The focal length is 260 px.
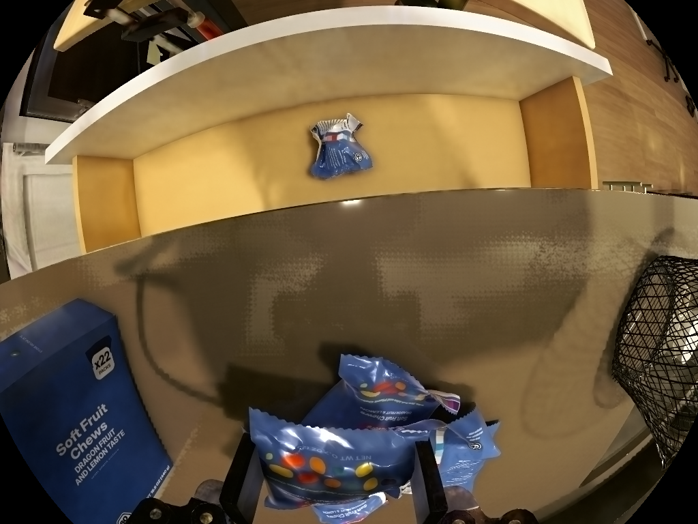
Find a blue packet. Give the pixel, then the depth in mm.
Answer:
[295,458], 79 mm

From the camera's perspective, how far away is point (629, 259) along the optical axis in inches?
4.29

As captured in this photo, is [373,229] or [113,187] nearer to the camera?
[373,229]

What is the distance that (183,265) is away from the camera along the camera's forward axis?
0.11 m

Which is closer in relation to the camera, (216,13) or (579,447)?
(579,447)

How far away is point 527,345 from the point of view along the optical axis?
12.2cm

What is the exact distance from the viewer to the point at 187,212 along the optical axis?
28.2cm

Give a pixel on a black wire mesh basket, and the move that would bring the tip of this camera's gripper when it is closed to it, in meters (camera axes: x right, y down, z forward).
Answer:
[630, 306], offset (0.210, -0.047, 0.012)

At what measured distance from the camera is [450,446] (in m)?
0.12

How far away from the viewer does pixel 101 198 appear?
0.21 m

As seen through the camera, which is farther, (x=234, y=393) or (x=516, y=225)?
(x=234, y=393)

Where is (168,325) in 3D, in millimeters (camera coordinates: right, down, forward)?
(-103, 36, 122)

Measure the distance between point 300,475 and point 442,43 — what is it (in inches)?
10.52

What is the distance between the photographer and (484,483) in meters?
0.16

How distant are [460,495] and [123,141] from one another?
389 mm

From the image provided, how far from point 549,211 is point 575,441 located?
0.26m

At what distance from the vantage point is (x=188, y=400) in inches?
5.32

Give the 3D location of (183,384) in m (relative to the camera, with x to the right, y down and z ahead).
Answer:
(-0.107, 0.079, 0.132)

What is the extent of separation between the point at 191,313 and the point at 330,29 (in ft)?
0.62
